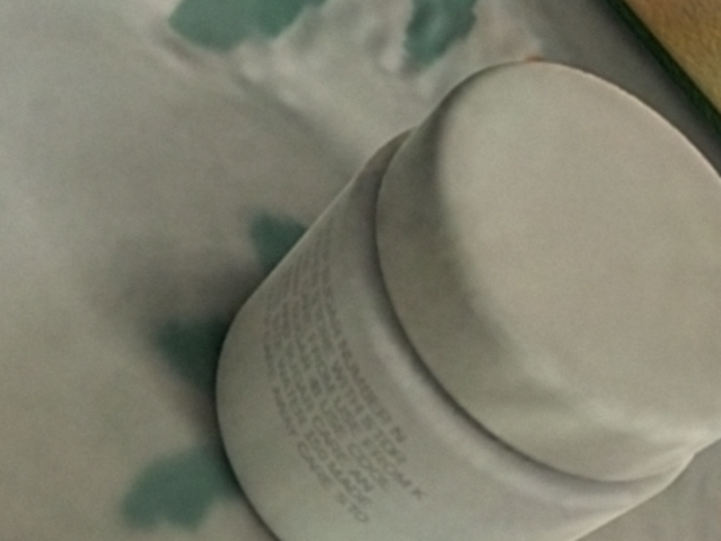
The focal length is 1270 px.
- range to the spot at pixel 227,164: 0.179 m
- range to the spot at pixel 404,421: 0.127 m
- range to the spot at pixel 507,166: 0.129 m
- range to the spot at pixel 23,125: 0.165 m
